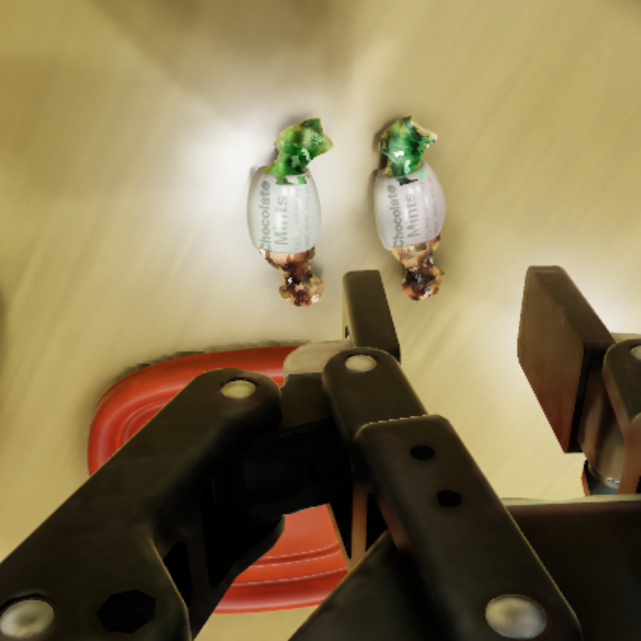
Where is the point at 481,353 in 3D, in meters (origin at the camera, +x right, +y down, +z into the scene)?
(0.054, 0.011, 0.277)

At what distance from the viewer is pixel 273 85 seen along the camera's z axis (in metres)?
0.232

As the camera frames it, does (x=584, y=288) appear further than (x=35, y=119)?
Yes

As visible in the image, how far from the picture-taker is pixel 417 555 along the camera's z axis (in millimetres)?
83

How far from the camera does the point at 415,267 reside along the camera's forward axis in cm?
25.0

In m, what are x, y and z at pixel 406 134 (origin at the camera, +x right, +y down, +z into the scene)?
(0.024, -0.051, 0.231)

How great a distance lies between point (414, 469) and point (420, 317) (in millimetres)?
177

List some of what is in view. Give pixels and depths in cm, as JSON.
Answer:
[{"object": "wrapped mint", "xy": [406, 226], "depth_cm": 23.8}]

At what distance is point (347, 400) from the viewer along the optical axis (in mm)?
116

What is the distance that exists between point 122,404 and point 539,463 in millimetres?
151

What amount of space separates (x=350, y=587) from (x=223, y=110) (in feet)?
0.569

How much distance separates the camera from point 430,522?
0.086 metres

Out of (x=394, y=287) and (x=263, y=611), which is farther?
(x=263, y=611)

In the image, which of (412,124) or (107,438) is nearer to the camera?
(412,124)

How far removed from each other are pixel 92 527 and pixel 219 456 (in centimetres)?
2.1

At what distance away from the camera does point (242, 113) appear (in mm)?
235

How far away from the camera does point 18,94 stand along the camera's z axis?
0.750 ft

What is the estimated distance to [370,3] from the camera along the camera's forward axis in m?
0.224
